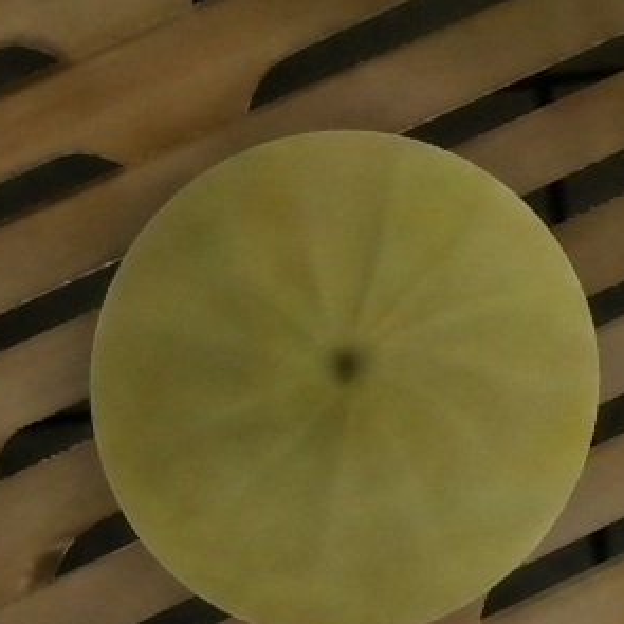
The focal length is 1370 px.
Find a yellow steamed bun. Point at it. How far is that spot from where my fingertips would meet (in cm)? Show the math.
Where the fingertips would meet: at (389, 577), depth ≈ 11.8 cm
Yellow steamed bun: at (345, 432), depth ≈ 12.9 cm
Ahead = object depth − fingertip depth = 12.9 − 11.8 = 1.1 cm
Right of the fingertips ≈ -0.4 cm
Down from the fingertips ≈ -1.1 cm
Straight-line distance = √(ahead² + right² + down²) = √(1.1² + (-0.4)² + (-1.1)²) = 1.6 cm
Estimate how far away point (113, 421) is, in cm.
13.8
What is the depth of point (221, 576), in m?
0.14
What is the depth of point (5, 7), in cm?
16.6
